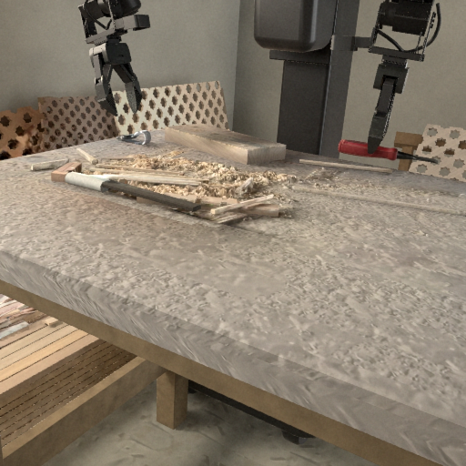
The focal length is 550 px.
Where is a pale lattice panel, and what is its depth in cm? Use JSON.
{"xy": [150, 96], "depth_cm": 258.5}
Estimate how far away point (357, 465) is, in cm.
159.4
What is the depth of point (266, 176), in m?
1.094
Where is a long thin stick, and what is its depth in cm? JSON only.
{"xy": [350, 196], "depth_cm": 99.4}
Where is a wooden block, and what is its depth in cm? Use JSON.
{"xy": [249, 148], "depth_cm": 118.9}
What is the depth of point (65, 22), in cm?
233.2
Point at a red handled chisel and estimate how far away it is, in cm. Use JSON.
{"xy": [357, 148], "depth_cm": 110.3}
